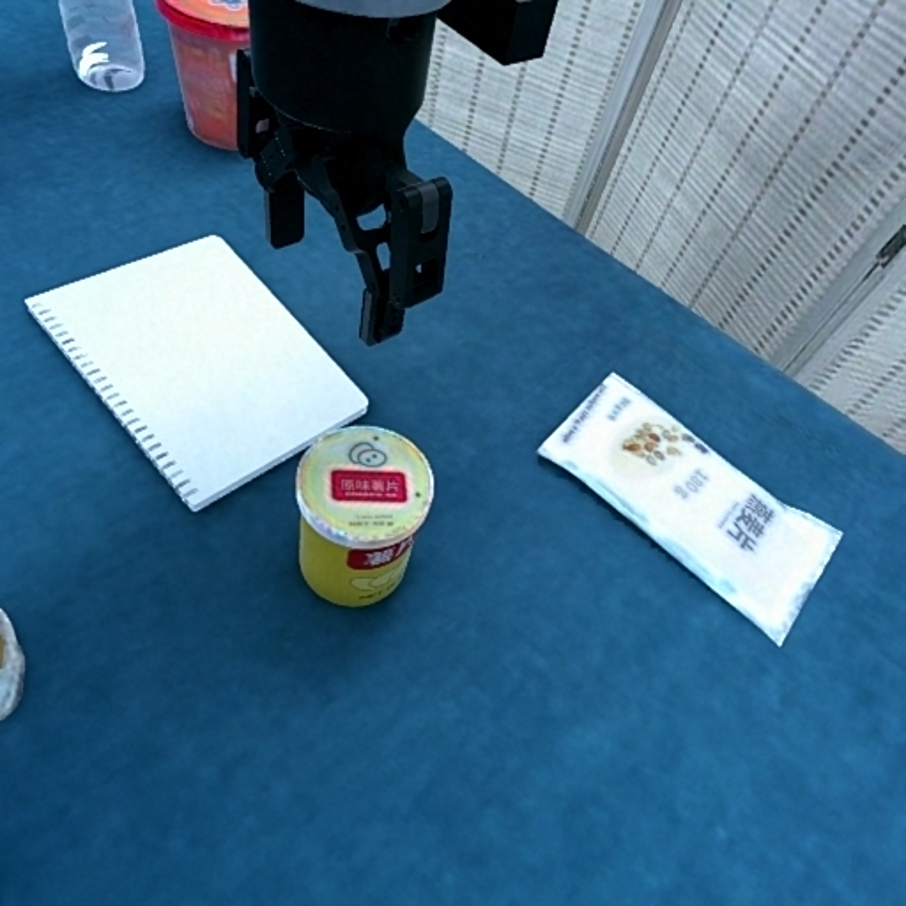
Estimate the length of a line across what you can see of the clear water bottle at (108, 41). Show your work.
Real size ≈ 6.4 cm
Opposite edges: (69, 49), (139, 35)
Apparent size = √((139 - 69)² + (49 - 35)²) = 71 px
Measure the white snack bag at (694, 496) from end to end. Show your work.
Real size ≈ 20.8 cm
Opposite edges: (580, 406), (812, 590)
Apparent size = √((812 - 580)² + (590 - 406)²) = 296 px
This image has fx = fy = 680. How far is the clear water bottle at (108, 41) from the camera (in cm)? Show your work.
Depth = focal length · real size / apparent size = 680 · 6.4 / 71 = 61.3 cm
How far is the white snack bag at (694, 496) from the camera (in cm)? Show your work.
Depth = focal length · real size / apparent size = 680 · 20.8 / 296 = 47.8 cm
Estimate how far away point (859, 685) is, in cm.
43.5
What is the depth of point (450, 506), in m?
0.45
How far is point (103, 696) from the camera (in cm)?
34.7
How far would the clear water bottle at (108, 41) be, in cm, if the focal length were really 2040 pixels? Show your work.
Depth = focal length · real size / apparent size = 2040 · 6.4 / 71 = 183.9 cm
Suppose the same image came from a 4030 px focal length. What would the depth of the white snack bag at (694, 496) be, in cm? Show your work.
Depth = focal length · real size / apparent size = 4030 · 20.8 / 296 = 283.2 cm
